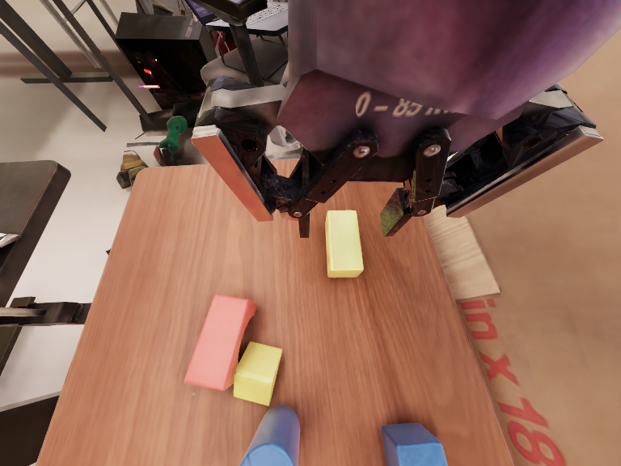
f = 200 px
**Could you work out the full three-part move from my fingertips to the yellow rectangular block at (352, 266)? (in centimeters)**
Right 0.7 cm / down 2.8 cm / forward 1.6 cm.

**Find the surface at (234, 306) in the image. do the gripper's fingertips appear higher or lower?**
Higher.

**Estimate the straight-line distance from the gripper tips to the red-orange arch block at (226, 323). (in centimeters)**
11.9 cm.

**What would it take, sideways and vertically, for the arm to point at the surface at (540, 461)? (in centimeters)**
Right 13.8 cm / down 16.3 cm.

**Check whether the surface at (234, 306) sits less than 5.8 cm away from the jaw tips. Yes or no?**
No.

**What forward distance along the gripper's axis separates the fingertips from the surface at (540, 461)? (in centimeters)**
4.5 cm.

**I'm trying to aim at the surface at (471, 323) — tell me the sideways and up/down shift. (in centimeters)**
Right 12.8 cm / down 7.2 cm.

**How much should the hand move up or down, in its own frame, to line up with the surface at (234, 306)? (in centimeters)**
Down 6.0 cm.

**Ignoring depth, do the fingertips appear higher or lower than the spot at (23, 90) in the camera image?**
Lower.

